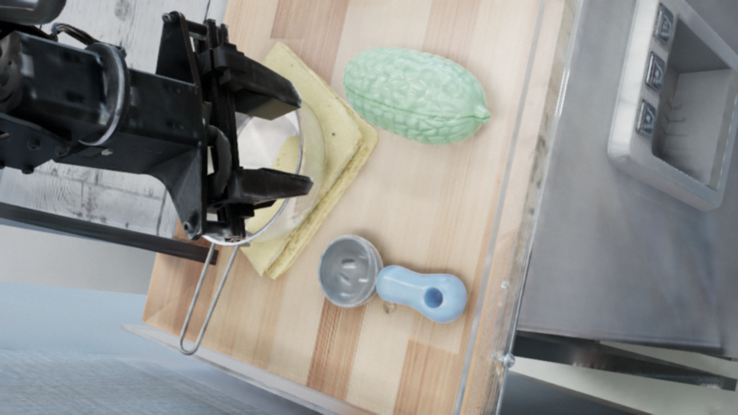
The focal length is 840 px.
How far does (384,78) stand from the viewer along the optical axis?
398 millimetres

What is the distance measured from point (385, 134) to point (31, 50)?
19.9 cm

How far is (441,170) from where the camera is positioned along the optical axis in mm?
420

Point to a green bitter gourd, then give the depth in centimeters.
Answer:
(420,81), 38.6 centimeters

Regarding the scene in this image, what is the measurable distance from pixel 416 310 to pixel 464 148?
0.273 feet

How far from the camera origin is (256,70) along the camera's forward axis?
387 mm

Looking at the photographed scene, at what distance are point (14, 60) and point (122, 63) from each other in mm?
38

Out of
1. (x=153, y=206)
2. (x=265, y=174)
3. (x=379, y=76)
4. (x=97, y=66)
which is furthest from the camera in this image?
(x=153, y=206)

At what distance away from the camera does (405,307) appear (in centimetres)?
42.0

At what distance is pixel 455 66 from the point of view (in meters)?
0.390

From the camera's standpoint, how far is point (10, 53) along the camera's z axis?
0.295 m

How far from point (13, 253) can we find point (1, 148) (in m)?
1.493

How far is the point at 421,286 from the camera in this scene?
392mm

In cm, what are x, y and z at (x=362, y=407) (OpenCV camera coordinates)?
(-0.3, 10.1, 42.7)

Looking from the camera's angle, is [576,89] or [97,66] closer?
[97,66]

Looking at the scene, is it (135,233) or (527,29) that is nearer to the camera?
(527,29)

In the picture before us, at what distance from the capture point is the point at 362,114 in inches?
16.38

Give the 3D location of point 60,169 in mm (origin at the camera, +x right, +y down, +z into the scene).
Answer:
(-175, -21, 478)
